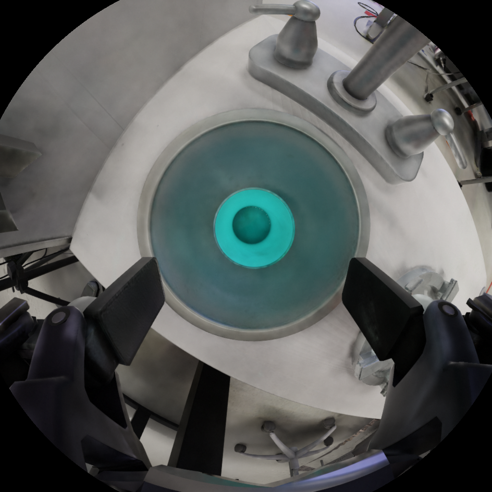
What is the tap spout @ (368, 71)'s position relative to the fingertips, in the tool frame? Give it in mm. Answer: The gripper-frame move from the fingertips to the tap spout @ (368, 71) is 64 mm right, 109 mm up and 14 mm forward.
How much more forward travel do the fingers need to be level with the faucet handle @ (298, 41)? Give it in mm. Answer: Ignoring sideways offset, the faucet handle @ (298, 41) is ahead of the fingertips along the gripper's axis by 27 mm.
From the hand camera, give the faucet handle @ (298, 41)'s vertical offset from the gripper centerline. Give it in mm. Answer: The up/down offset of the faucet handle @ (298, 41) from the tool axis, in the gripper's frame, is 132 mm up.
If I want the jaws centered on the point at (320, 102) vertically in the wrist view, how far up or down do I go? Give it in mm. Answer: On the wrist cam picture, the point at (320, 102) is away from where the fingers aim, vertically, by 94 mm up.
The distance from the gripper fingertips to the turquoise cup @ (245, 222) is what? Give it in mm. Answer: Distance from the fingertips to the turquoise cup @ (245, 222): 99 mm.
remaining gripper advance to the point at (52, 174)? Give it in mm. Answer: The point at (52, 174) lies ahead of the gripper tips, along the gripper axis, by 8 mm.
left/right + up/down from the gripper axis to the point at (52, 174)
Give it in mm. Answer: To face the point at (52, 174) head-on, the hand should translate 128 mm left and 57 mm up.
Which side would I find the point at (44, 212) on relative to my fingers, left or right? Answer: With respect to the fingers, the point at (44, 212) is located on the left.
